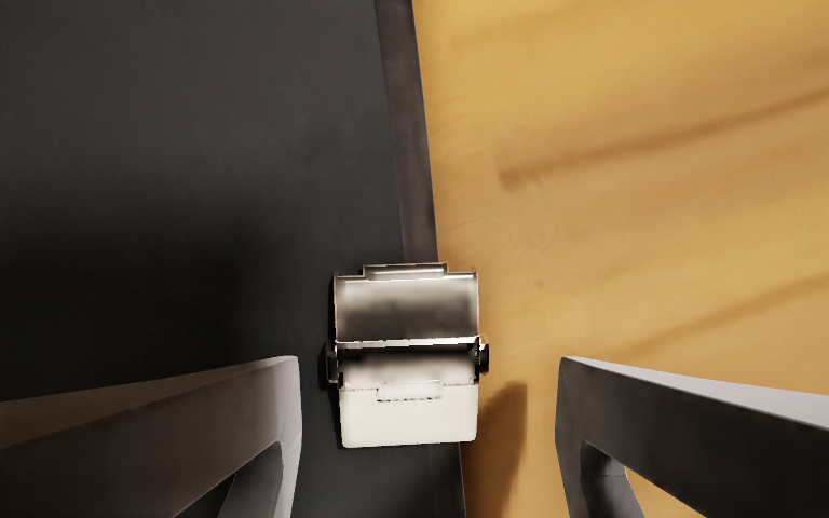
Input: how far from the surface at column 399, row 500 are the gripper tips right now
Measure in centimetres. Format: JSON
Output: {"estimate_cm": 2.6}
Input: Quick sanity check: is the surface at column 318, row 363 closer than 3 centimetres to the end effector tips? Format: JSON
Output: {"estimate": true}
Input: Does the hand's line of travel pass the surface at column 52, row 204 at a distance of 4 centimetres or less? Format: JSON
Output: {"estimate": false}
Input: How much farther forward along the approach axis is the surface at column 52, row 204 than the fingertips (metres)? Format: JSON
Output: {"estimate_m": 0.005}
